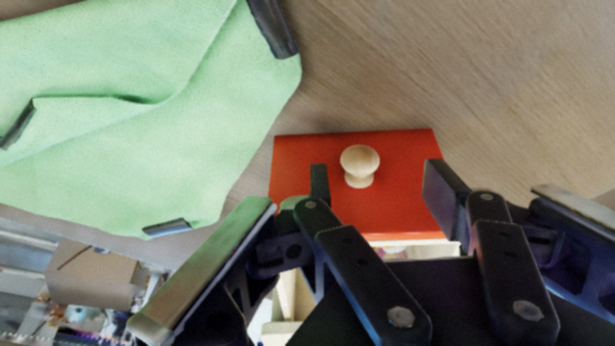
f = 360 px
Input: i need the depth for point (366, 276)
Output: about 8.3 cm
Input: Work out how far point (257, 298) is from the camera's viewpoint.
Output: about 11.5 cm
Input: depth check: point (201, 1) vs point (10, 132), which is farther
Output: point (10, 132)
